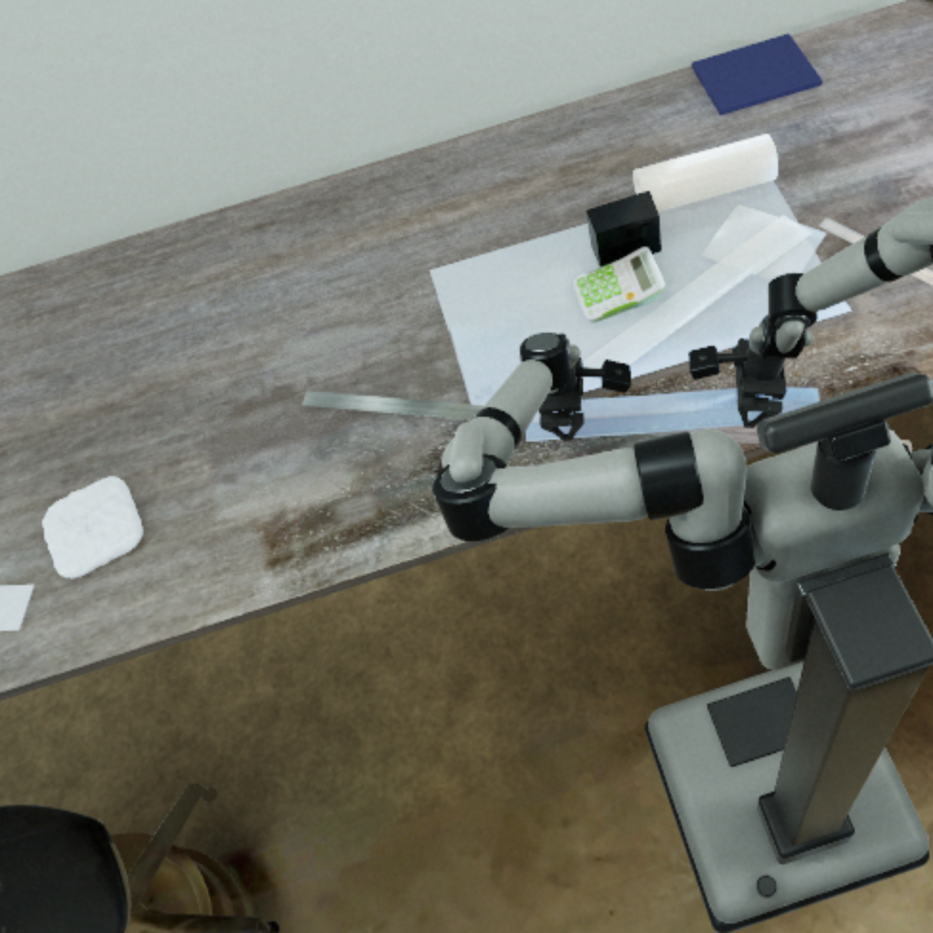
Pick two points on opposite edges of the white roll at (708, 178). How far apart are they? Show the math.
Physical size ≈ 8.4 cm
Edge pixels: (700, 151), (713, 196)
Size in pixels = √((713 − 700)² + (196 − 151)²) = 47 px
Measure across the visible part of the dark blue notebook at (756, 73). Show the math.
Physical size ≈ 22.2 cm
Edge pixels: (704, 89), (806, 58)
Size in pixels = √((806 − 704)² + (89 − 58)²) = 107 px
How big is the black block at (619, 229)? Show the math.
Physical size ≈ 12.5 cm
Edge pixels: (591, 237), (659, 220)
Size in pixels = √((659 − 591)² + (237 − 220)²) = 70 px
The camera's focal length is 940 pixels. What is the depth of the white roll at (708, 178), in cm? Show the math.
Distance from the camera = focal length × physical size / size in pixels = 940 × 8.4 / 47 = 168.0 cm
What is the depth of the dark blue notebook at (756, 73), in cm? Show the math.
Distance from the camera = focal length × physical size / size in pixels = 940 × 22.2 / 107 = 195.0 cm
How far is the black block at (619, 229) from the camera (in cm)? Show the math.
Distance from the camera = focal length × physical size / size in pixels = 940 × 12.5 / 70 = 167.9 cm
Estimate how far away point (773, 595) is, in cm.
116.2
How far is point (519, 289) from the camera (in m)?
1.735
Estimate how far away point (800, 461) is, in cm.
107.3
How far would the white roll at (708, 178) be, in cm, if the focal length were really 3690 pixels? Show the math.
Distance from the camera = focal length × physical size / size in pixels = 3690 × 8.4 / 47 = 659.5 cm
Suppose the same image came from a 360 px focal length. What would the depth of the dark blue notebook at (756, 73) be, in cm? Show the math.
Distance from the camera = focal length × physical size / size in pixels = 360 × 22.2 / 107 = 74.7 cm
